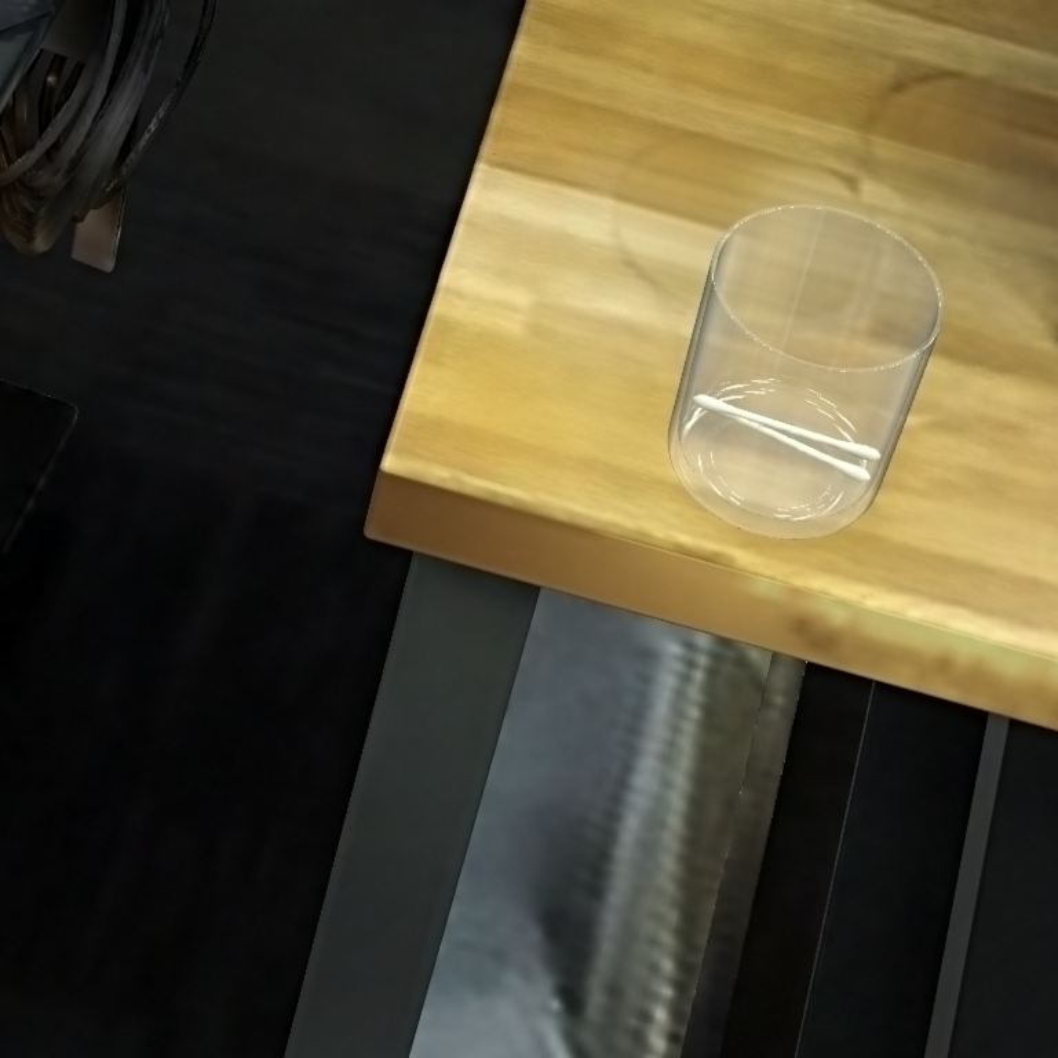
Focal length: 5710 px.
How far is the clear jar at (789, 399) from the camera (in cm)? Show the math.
True span ~ 12.5 cm
Edges: (746, 531), (852, 213)
Span in the image = sqrt((852 - 746)**2 + (531 - 213)**2) = 335 px
Distance from the camera = focal length * true span / span in the image = 5710 * 12.5 / 335 = 213.1 cm
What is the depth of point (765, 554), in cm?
214.0
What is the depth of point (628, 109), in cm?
229.8
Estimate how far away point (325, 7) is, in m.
3.439
